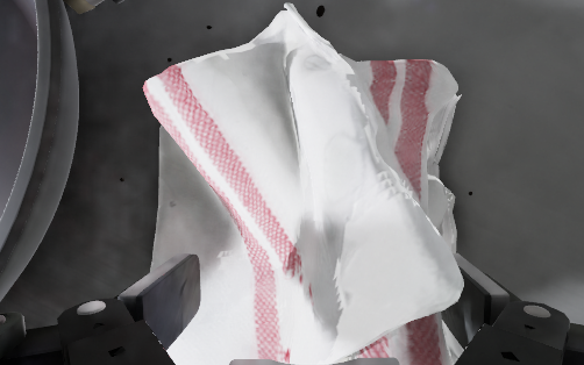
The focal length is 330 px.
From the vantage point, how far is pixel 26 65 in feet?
0.627

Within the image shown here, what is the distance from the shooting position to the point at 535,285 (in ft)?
0.504

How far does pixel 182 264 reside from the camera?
0.353 feet

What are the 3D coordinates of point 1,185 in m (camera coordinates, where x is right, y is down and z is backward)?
(-0.148, 0.002, -0.183)

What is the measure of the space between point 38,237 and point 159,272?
0.280 ft

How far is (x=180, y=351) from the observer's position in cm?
13.8

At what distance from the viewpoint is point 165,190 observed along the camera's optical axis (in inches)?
6.56

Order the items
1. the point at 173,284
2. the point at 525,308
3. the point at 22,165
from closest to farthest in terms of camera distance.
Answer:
the point at 525,308 < the point at 173,284 < the point at 22,165

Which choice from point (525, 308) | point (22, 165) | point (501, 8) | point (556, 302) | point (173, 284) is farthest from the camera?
point (501, 8)

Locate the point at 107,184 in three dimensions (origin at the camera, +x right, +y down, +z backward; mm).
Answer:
(-97, 1, -183)

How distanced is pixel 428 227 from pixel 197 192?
11.9 centimetres

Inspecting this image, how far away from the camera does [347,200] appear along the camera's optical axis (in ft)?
0.280

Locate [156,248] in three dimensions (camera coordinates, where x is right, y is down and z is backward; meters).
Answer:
(-0.063, 0.031, -0.159)

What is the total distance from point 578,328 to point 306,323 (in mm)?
71

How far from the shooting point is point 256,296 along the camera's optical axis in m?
0.136

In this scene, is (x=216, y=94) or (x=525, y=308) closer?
(x=525, y=308)

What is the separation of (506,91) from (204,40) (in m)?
0.168

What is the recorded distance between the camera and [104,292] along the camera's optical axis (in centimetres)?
17.6

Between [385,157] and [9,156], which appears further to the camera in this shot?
[9,156]

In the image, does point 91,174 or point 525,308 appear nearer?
point 525,308

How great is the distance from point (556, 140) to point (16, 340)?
22.2 cm

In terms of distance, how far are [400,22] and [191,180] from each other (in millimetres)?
141

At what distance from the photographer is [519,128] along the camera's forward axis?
164mm
